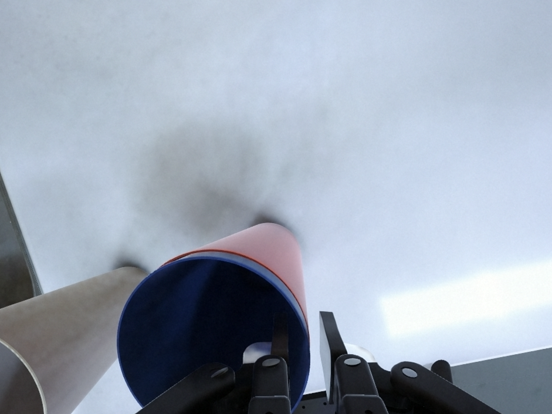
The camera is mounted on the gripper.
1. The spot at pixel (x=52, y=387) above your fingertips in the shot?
Nope.
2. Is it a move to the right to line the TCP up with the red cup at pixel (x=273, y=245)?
Nope.
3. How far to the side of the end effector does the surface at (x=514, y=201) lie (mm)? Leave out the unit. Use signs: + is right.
186
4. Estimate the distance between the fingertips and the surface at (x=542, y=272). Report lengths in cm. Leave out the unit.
24.6
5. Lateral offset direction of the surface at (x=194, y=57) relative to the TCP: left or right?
left
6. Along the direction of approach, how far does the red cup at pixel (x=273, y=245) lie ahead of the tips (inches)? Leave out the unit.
1.7
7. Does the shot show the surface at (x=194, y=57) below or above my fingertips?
Above.
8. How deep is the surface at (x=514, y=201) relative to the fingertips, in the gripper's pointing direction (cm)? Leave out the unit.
12.5
